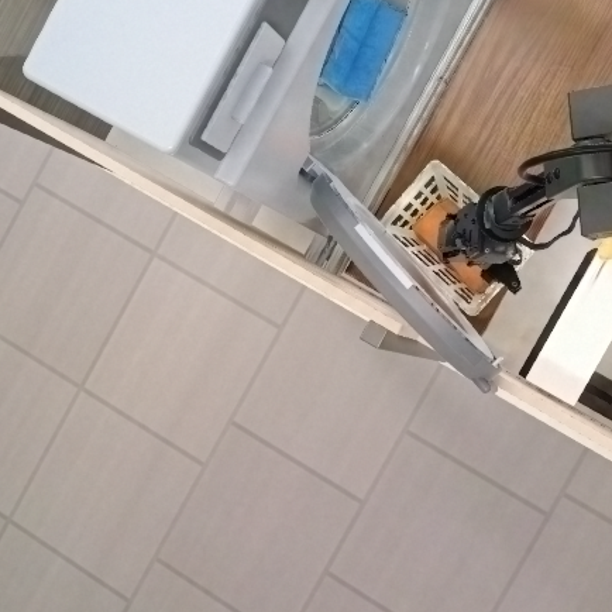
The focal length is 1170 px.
How far is the washing machine soap drawer @ [265, 52] from the blue cloth @ [370, 52]? Round it. Spell it out. Answer: Thirty-two centimetres.
How far is the washing machine door @ [433, 326] from the surface at [14, 467]? Round it. Spell it out. Answer: One hundred sixty centimetres.
How far is the surface at [350, 590] from the surface at [550, 432]? Round it. Spell it out. Answer: Forty-eight centimetres.
